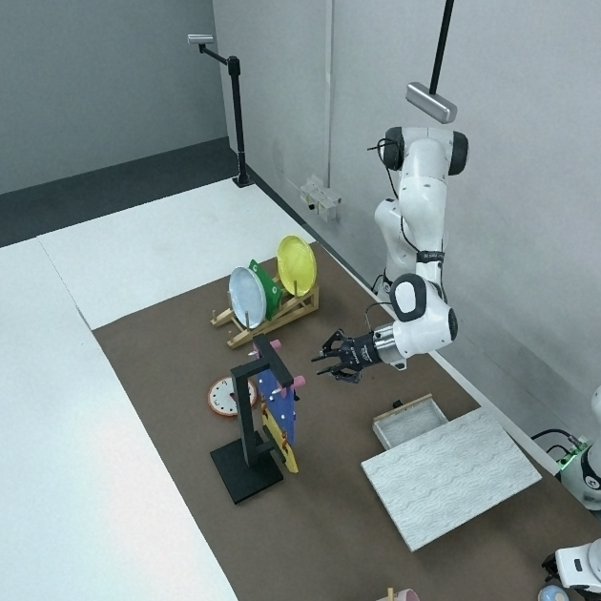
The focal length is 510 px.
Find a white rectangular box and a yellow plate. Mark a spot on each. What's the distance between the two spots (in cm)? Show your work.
White rectangular box: pixel (427, 489), depth ≈ 119.2 cm
Yellow plate: pixel (298, 260), depth ≈ 154.2 cm
Offset in the image plane ≈ 68.1 cm
Depth offset = 154.2 − 119.2 = 35.0 cm
Total distance = √(offset in the image plane² + depth offset²) = √(68.1² + 35.0²) = 76.6 cm
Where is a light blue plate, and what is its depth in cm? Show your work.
Pixel: (245, 279)
Opposite edges: (242, 266), (254, 328)
Span in pixels = √((254 − 242)² + (328 − 266)²) = 63 px
True span ≈ 18.3 cm
Distance = focal length × true span ÷ span in pixels = 510 × 18.3 ÷ 63 = 148.1 cm
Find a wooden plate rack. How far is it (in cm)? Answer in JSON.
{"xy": [237, 341], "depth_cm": 150.1}
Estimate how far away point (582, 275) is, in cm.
168.5
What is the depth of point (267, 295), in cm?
150.7
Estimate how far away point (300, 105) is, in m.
2.635
